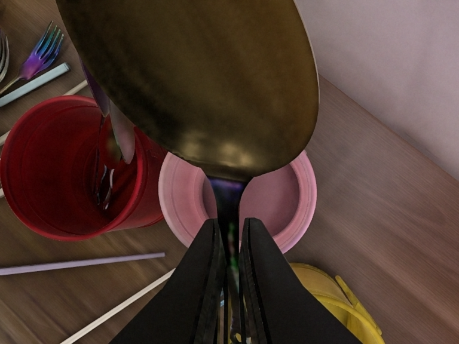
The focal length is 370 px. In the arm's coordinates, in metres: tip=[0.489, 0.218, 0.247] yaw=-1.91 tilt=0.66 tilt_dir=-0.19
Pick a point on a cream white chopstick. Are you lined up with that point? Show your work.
Cream white chopstick: at (91, 325)
Going straight down, the gripper lands at: (261, 203)
Gap right in the image ≈ -0.155 m
Gap up in the image ≈ -0.102 m
Image right, in the arm's axes = (cos(yaw), sin(yaw)) = (cos(-1.91), sin(-1.91)) = (-0.333, -0.943)
Image up, in the arm's axes = (-sin(yaw), cos(yaw)) = (0.943, -0.333)
Move = gap right × image right + gap up × image up = -0.155 × (-0.333, -0.943) + (-0.102) × (0.943, -0.333) = (-0.045, 0.180) m
Target = tip + move = (0.489, 0.218) + (-0.045, 0.180) = (0.444, 0.398) m
Distance to move = √((-0.045)² + 0.180²) = 0.186 m
Lined up (within 0.02 m)? 0.186 ≥ 0.02, so no
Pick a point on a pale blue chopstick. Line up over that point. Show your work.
Pale blue chopstick: at (62, 70)
Going straight down, the gripper lands at: (261, 203)
Gap right in the image ≈ -0.176 m
Gap up in the image ≈ 0.129 m
Image right, in the arm's axes = (cos(yaw), sin(yaw)) = (cos(-1.91), sin(-1.91)) = (-0.333, -0.943)
Image up, in the arm's axes = (-sin(yaw), cos(yaw)) = (0.943, -0.333)
Move = gap right × image right + gap up × image up = -0.176 × (-0.333, -0.943) + 0.129 × (0.943, -0.333) = (0.180, 0.123) m
Target = tip + move = (0.489, 0.218) + (0.180, 0.123) = (0.669, 0.341) m
Distance to move = √(0.180² + 0.123²) = 0.218 m
Lined up to begin with (within 0.02 m)? 0.218 ≥ 0.02, so no
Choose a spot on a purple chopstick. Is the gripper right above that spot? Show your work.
Purple chopstick: at (46, 266)
Going straight down, the gripper lands at: (261, 203)
Gap right in the image ≈ -0.197 m
Gap up in the image ≈ -0.049 m
Image right, in the arm's axes = (cos(yaw), sin(yaw)) = (cos(-1.91), sin(-1.91)) = (-0.333, -0.943)
Image up, in the arm's axes = (-sin(yaw), cos(yaw)) = (0.943, -0.333)
Move = gap right × image right + gap up × image up = -0.197 × (-0.333, -0.943) + (-0.049) × (0.943, -0.333) = (0.019, 0.202) m
Target = tip + move = (0.489, 0.218) + (0.019, 0.202) = (0.508, 0.420) m
Distance to move = √(0.019² + 0.202²) = 0.203 m
Lined up (within 0.02 m)? 0.203 ≥ 0.02, so no
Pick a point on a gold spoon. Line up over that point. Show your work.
Gold spoon: at (106, 149)
Going straight down, the gripper lands at: (261, 203)
Gap right in the image ≈ -0.082 m
Gap up in the image ≈ 0.039 m
Image right, in the arm's axes = (cos(yaw), sin(yaw)) = (cos(-1.91), sin(-1.91)) = (-0.333, -0.943)
Image up, in the arm's axes = (-sin(yaw), cos(yaw)) = (0.943, -0.333)
Move = gap right × image right + gap up × image up = -0.082 × (-0.333, -0.943) + 0.039 × (0.943, -0.333) = (0.064, 0.064) m
Target = tip + move = (0.489, 0.218) + (0.064, 0.064) = (0.553, 0.282) m
Distance to move = √(0.064² + 0.064²) = 0.091 m
Lined up to begin with (within 0.02 m)? 0.091 ≥ 0.02, so no
